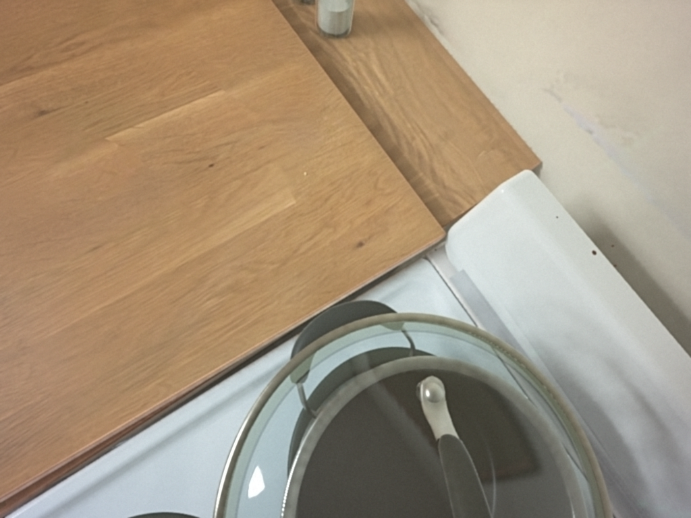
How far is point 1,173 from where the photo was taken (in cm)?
30.5

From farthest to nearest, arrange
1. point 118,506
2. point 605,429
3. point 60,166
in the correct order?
point 60,166 → point 605,429 → point 118,506

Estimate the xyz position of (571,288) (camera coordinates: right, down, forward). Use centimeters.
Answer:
(17.2, 2.2, 25.7)

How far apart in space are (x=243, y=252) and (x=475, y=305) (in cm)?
23.3

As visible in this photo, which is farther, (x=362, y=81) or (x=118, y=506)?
(x=362, y=81)

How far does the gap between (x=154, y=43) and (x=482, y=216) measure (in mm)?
380

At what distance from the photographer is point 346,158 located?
345 mm

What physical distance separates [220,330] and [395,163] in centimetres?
25.2

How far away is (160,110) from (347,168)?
0.196 metres

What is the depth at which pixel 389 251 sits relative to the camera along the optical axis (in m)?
0.323

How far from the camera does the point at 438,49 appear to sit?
432mm

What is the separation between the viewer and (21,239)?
29.1cm

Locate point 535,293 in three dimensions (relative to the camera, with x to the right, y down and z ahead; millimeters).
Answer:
(160, 29, 284)

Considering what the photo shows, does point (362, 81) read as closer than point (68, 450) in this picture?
No

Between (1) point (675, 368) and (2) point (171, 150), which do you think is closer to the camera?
(1) point (675, 368)

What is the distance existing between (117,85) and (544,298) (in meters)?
0.449

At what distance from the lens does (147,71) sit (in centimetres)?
34.8

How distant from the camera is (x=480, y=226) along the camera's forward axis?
0.987 ft

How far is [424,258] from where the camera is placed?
36.2 cm

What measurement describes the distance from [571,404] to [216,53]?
493 mm

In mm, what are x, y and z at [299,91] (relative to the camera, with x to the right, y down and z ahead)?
(-49, -179, 361)

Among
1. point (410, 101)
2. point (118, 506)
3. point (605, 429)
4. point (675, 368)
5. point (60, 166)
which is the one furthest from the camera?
point (410, 101)

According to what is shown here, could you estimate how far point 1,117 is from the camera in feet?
1.047
